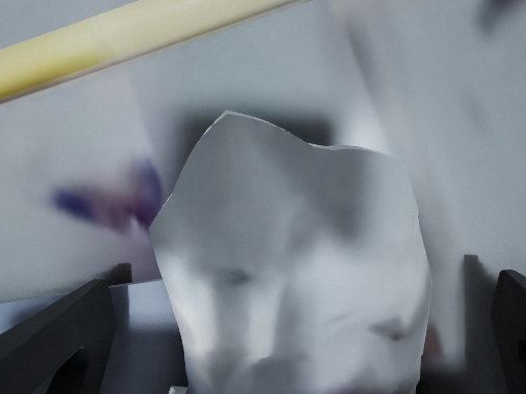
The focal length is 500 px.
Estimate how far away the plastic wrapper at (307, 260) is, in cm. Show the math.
Physical span: about 5.7 cm
Edge pixels: (156, 260), (427, 260)
Span in the image = 427 - 156 = 271 px
Distance = focal length * physical span / span in the image = 500 * 5.7 / 271 = 10.5 cm
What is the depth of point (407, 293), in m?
0.11
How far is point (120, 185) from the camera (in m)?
0.13
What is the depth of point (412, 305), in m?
0.11
